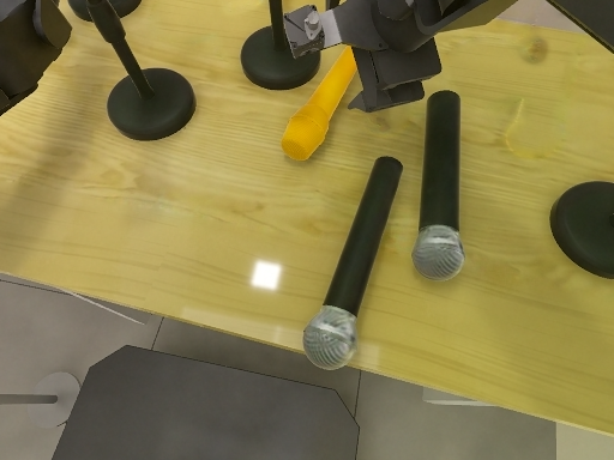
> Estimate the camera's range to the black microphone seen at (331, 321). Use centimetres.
around 31.9 centimeters
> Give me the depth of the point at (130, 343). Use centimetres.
around 108.0 centimeters
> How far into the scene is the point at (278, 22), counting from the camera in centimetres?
around 45.3 centimeters
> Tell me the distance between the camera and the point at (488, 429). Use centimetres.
around 97.1 centimeters
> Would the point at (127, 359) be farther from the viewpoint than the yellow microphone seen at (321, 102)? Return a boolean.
true
